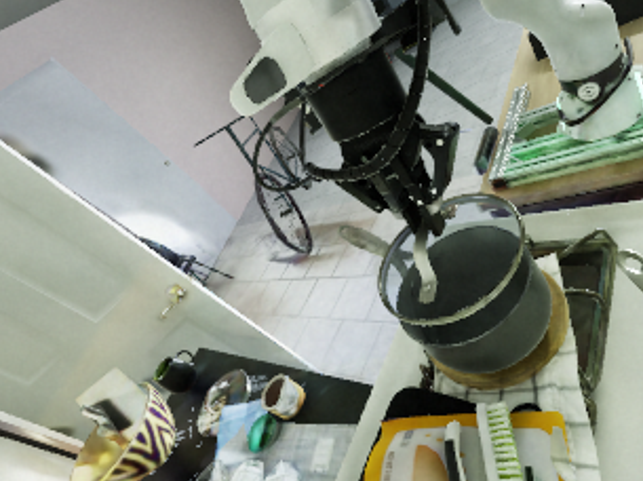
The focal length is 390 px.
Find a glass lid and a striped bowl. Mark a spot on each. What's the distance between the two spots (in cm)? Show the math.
Glass lid: pixel (445, 275), depth ≈ 37.1 cm
Striped bowl: pixel (98, 452), depth ≈ 111.5 cm
Offset in the image plane ≈ 100.0 cm
Depth offset = 111.5 − 37.1 = 74.4 cm
Distance = √(offset in the image plane² + depth offset²) = √(100.0² + 74.4²) = 124.6 cm
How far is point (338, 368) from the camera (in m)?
2.002
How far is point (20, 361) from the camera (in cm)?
131.4
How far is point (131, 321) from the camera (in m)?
1.420
